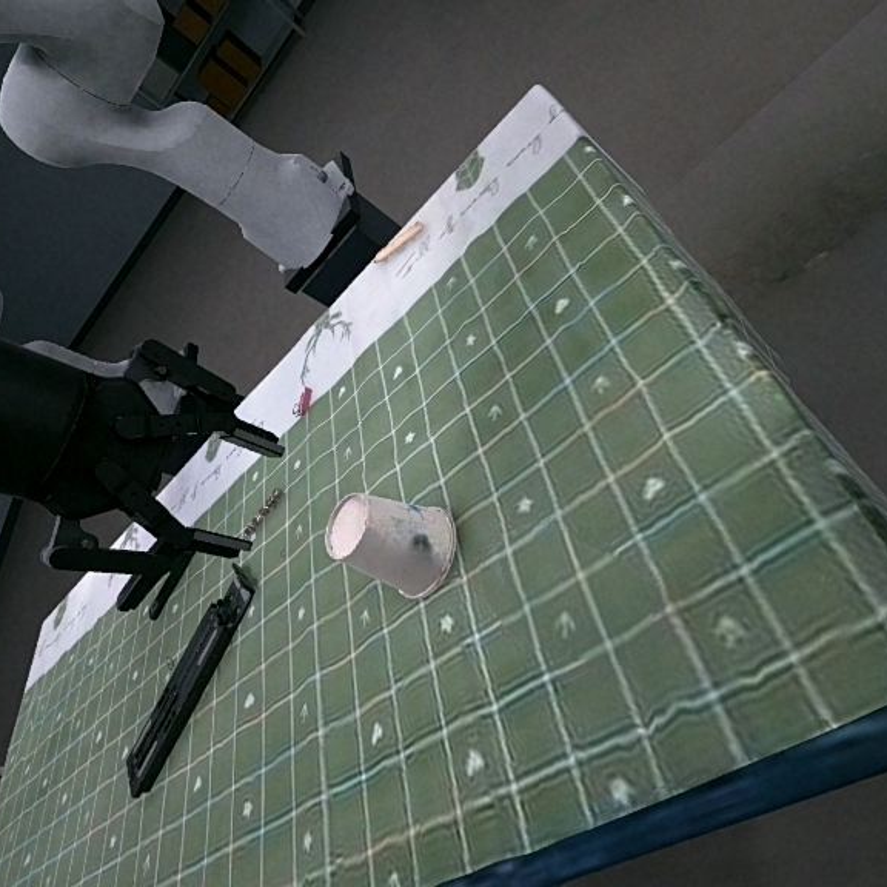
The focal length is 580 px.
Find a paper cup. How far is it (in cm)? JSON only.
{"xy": [381, 507], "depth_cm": 44.8}
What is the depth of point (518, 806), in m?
0.367
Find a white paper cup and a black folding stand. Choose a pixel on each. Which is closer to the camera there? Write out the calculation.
White paper cup: pixel (362, 530), depth ~ 43.8 cm
Black folding stand: pixel (208, 652), depth ~ 66.3 cm
Depths: 43.8 < 66.3
Closer: white paper cup
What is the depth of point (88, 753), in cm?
82.4
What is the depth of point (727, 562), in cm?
33.3
